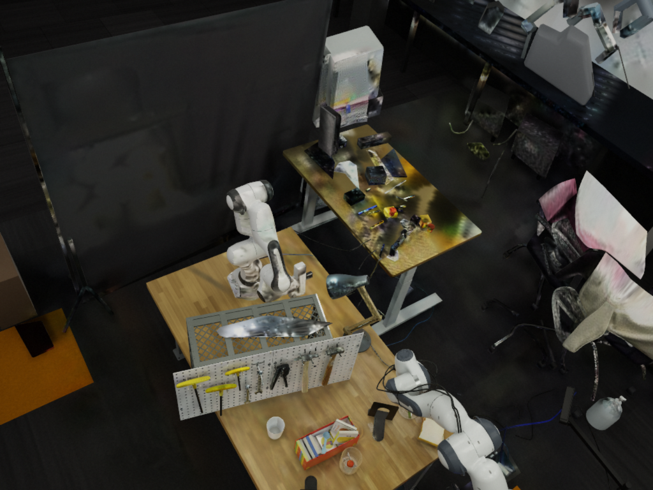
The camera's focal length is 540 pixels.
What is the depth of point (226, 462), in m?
3.00
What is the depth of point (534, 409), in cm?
345.7
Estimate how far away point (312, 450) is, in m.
2.30
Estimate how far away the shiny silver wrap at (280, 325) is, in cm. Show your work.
Actual size ≈ 46.3 cm
Edges: (220, 326), (328, 325)
Size in pixels = √((328 - 220)² + (326 - 325)²) = 108 px
Distance = focal length × actual size / size in pixels = 540 × 46.3 / 108 = 231.5 cm
